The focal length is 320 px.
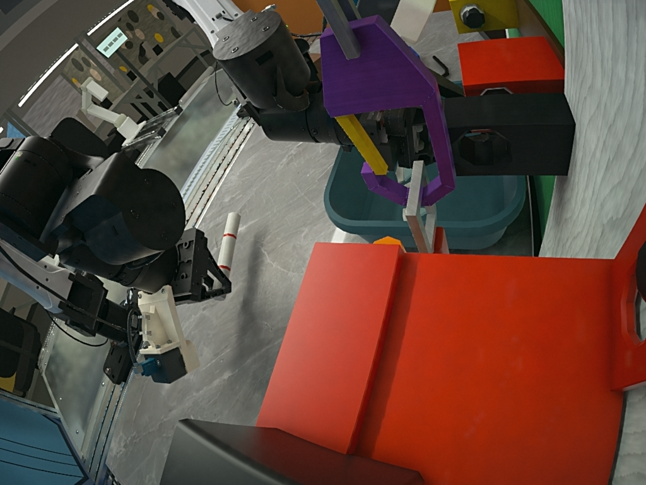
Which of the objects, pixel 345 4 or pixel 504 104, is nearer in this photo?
pixel 345 4

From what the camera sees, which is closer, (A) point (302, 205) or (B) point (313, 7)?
(A) point (302, 205)

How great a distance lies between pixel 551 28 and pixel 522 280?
15.4 cm

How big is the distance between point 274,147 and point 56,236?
1.403 feet

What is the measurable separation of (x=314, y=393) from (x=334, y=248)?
0.041 meters

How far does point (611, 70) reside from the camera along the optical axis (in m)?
0.048

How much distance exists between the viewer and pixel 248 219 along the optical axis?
0.479 meters

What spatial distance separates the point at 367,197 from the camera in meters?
0.381

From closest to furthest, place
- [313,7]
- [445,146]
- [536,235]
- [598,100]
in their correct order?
[598,100] < [445,146] < [536,235] < [313,7]

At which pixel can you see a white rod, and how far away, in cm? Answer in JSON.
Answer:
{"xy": [234, 225], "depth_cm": 41.6}

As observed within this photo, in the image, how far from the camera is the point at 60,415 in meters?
0.488

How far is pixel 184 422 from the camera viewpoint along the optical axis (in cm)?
4.7

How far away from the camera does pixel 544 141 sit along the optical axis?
4.16 inches

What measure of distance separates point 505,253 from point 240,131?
0.587 m

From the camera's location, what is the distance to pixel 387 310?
7.5cm

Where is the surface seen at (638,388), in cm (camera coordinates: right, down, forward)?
(6.3, 2.9, 3.6)

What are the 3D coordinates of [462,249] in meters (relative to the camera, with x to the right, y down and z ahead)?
(0.138, 0.007, 0.294)

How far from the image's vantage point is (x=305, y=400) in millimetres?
72
